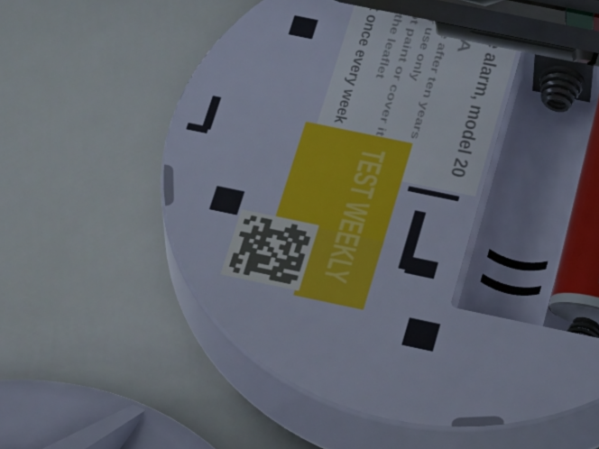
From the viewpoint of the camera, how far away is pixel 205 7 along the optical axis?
63.8 cm

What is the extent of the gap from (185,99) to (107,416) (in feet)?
0.184

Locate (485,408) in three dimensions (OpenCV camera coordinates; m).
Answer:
(0.029, 0.029, 0.537)

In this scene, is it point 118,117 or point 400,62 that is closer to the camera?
point 400,62

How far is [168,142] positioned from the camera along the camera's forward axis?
0.567 meters

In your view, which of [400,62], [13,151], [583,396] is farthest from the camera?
[13,151]

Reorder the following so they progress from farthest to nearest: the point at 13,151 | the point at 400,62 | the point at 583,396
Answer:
the point at 13,151
the point at 400,62
the point at 583,396

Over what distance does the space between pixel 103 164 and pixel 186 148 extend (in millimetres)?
55

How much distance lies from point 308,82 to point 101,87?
6.7cm

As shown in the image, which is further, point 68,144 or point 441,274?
point 68,144

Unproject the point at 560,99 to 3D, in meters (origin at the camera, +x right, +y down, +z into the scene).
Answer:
(0.044, -0.021, 0.576)

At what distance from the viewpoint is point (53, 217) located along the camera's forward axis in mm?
612

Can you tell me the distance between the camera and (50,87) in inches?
24.78

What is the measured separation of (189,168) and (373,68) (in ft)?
0.118

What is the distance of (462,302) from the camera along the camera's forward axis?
0.561 m

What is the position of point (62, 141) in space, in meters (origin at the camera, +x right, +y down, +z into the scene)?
(-0.043, -0.015, 0.622)

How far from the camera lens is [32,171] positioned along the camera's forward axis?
0.619m

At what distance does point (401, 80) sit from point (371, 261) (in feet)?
0.119

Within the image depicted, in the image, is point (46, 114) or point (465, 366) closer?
point (465, 366)

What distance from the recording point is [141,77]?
62.9cm

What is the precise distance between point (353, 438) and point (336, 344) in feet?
0.049

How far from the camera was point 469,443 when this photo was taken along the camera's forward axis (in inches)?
21.22

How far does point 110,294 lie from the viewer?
1.975ft
